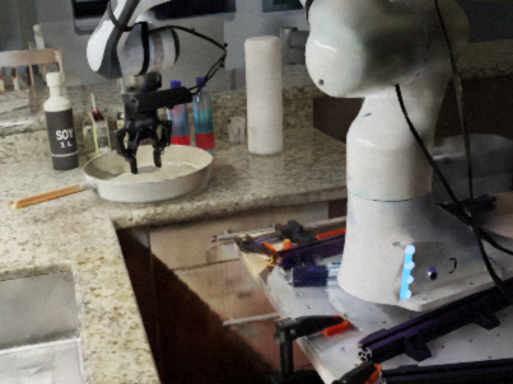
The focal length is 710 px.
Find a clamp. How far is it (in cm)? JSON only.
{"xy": [288, 233], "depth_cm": 127.3}
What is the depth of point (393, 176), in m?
0.901
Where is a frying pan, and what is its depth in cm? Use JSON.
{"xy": [106, 185], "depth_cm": 147.6}
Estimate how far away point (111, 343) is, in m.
0.965
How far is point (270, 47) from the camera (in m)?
1.681
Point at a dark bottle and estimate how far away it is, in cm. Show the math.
Position in the image: (59, 144)
Opposite edges: (53, 72), (67, 170)
Size in pixels = √((67 - 53)² + (170 - 72)²) = 99 px
Real size ≈ 24.1 cm
Depth = focal length · real size / size in pixels = 710 · 24.1 / 99 = 172.8 cm
